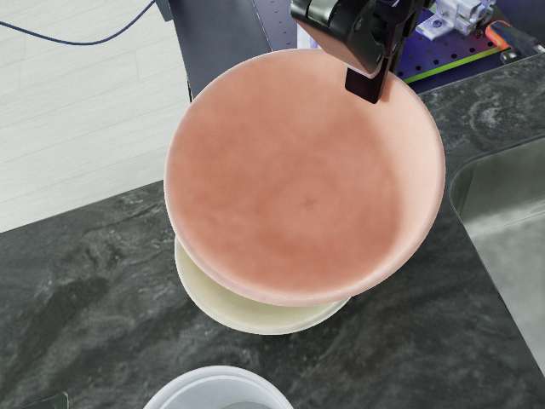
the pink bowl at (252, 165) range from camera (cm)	31.5
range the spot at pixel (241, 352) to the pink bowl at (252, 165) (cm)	15.9
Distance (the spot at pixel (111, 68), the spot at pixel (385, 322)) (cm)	179.7
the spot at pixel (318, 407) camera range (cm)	34.6
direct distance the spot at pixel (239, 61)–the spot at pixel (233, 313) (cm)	45.8
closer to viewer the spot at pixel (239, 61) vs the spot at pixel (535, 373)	spot at pixel (535, 373)
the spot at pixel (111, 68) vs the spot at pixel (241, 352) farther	spot at pixel (111, 68)
